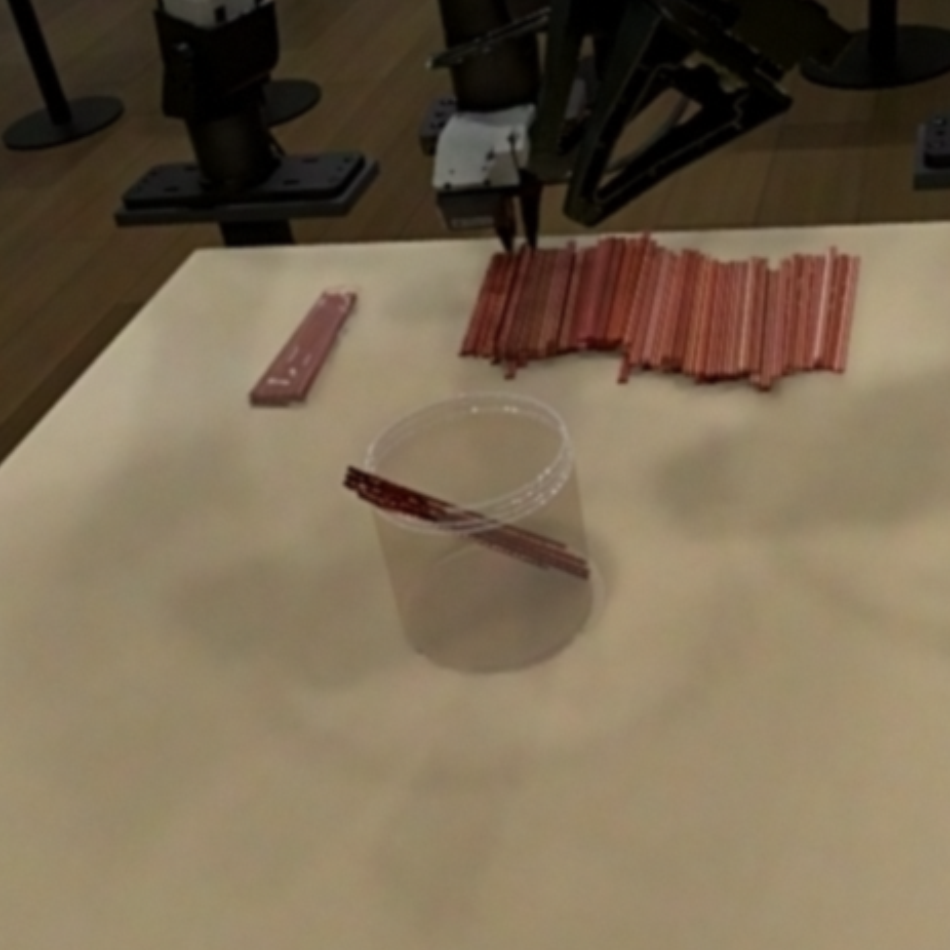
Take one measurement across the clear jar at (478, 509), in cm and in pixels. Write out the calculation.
Physical span ≈ 12.5 cm
Edge pixels: (453, 396), (514, 664)
Apparent span = sqrt((514 - 453)^2 + (664 - 396)^2) = 275 px
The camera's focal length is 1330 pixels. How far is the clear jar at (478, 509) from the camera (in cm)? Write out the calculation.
Distance from the camera = focal length * physical span / apparent span = 1330 * 12.5 / 275 = 60.5 cm
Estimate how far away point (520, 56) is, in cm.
80.8
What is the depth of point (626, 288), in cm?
82.2
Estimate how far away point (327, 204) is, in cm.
102.8
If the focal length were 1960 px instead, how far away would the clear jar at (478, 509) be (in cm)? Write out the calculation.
Distance from the camera = focal length * physical span / apparent span = 1960 * 12.5 / 275 = 89.1 cm
